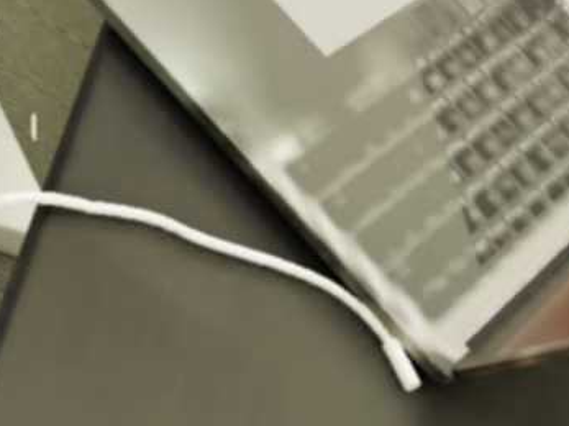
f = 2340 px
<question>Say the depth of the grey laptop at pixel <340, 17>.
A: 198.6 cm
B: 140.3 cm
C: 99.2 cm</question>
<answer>C: 99.2 cm</answer>
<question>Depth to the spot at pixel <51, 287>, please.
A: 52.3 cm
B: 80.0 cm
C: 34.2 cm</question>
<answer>B: 80.0 cm</answer>
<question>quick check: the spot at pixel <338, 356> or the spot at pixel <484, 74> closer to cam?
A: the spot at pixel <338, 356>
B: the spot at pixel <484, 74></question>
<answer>A: the spot at pixel <338, 356></answer>
